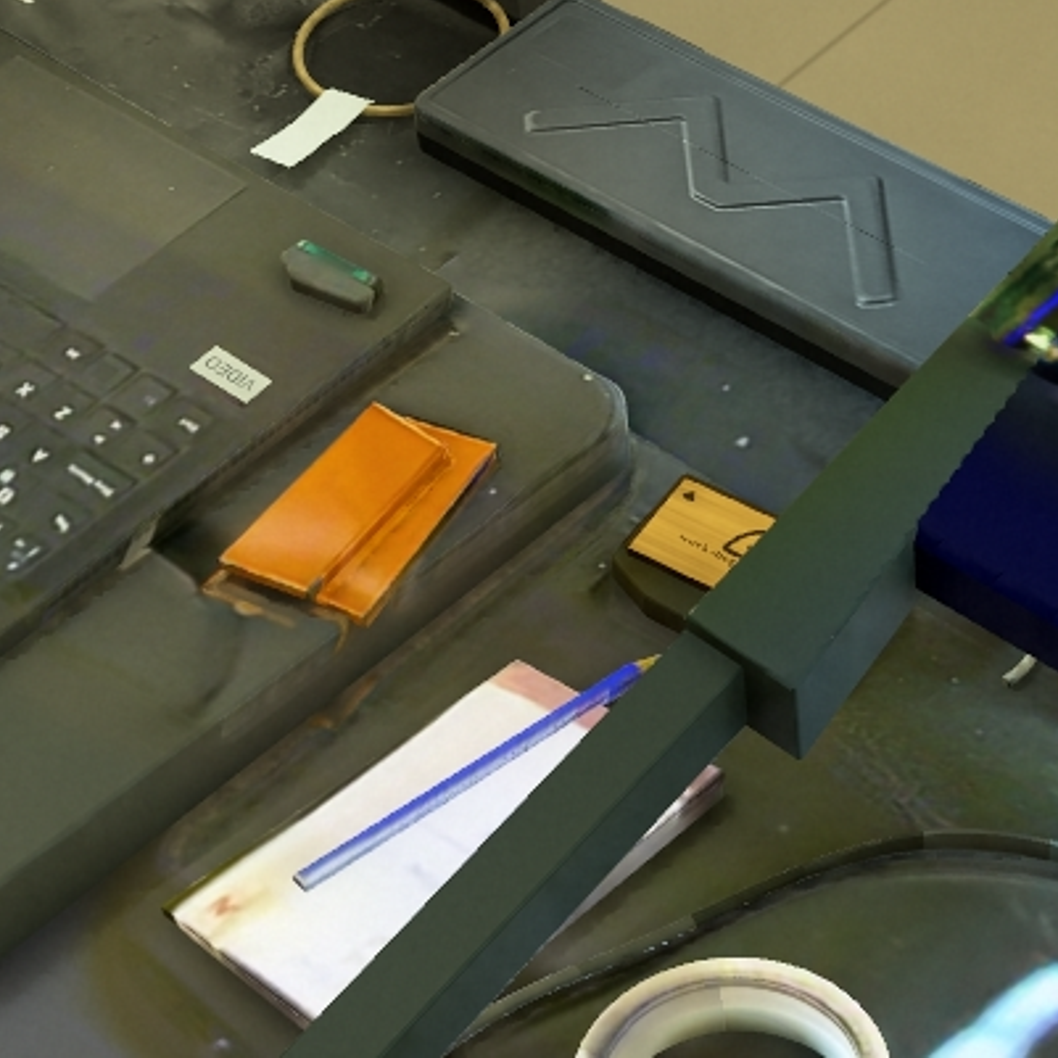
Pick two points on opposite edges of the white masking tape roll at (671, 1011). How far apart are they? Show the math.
Actual span ≈ 6.9 cm
Edge pixels: (610, 1007), (859, 1007)
Span in pixels = 859 − 610 = 249 px
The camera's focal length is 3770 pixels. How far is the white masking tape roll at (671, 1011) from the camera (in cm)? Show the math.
Depth = focal length × actual span ÷ span in pixels = 3770 × 6.9 ÷ 249 = 104.5 cm
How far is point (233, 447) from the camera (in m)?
1.213
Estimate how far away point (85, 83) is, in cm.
136.2
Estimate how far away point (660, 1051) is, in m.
1.068
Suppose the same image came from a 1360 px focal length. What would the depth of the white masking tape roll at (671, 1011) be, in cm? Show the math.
Depth = focal length × actual span ÷ span in pixels = 1360 × 6.9 ÷ 249 = 37.7 cm
